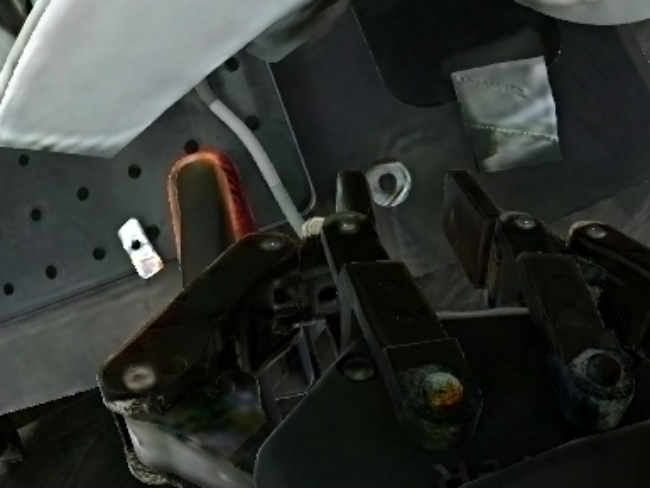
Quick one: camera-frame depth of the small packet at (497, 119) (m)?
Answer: 0.203 m
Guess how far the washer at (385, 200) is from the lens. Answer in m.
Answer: 0.207 m
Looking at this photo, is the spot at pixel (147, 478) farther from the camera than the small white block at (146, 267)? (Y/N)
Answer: N
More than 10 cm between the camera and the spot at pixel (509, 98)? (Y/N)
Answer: Y
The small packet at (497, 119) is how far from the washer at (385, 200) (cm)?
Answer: 5.5 cm
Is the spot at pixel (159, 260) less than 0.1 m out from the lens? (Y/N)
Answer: N
